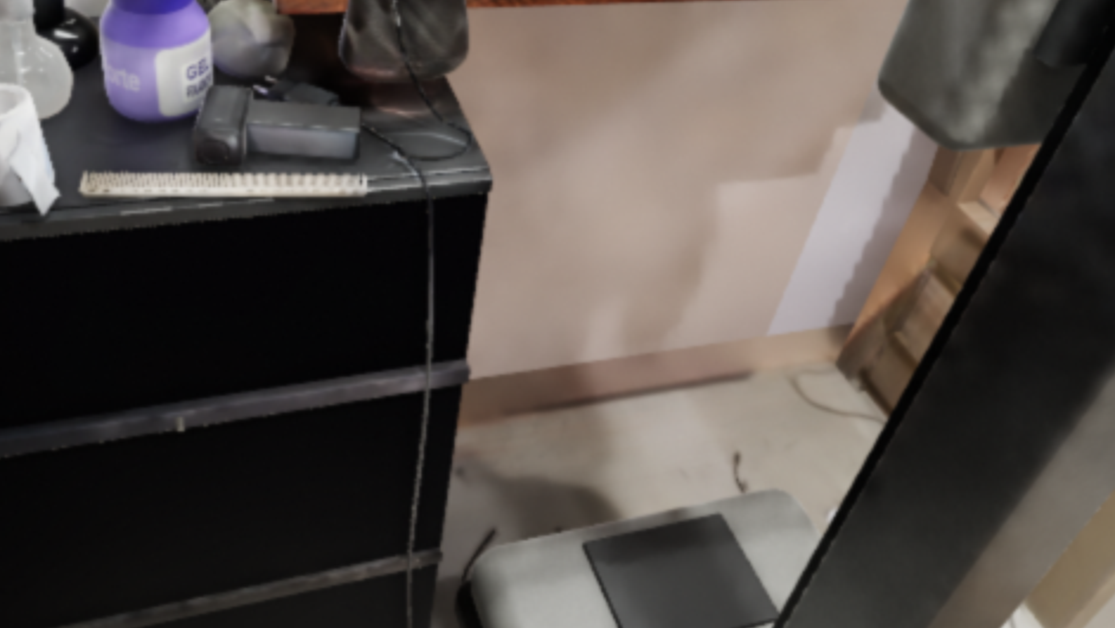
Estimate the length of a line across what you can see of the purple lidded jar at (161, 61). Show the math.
Actual size ≈ 8.7 cm
Opposite edges: (101, 61), (213, 61)
Size in pixels = 213 - 101 = 112 px
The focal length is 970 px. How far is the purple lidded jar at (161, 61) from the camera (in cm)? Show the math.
Depth = focal length * actual size / size in pixels = 970 * 8.7 / 112 = 75.3 cm
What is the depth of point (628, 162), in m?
1.466
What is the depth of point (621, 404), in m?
1.667
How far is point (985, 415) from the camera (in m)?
0.644
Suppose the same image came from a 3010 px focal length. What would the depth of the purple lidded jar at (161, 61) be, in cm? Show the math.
Depth = focal length * actual size / size in pixels = 3010 * 8.7 / 112 = 233.8 cm
